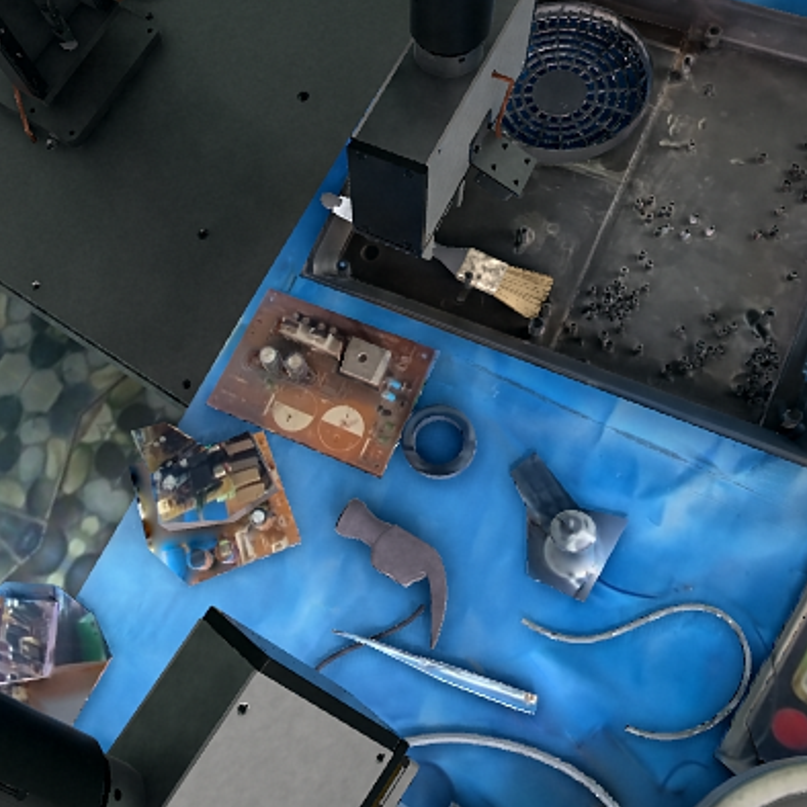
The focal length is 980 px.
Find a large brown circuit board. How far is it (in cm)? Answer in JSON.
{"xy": [269, 384], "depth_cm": 71.7}
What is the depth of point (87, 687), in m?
0.675
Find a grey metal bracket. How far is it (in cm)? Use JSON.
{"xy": [560, 560], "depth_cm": 64.2}
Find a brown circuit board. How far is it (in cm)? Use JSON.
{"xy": [173, 486], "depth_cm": 67.4}
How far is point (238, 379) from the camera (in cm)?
72.3
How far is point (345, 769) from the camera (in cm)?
35.5
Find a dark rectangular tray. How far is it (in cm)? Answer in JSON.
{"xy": [758, 130], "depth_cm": 69.7}
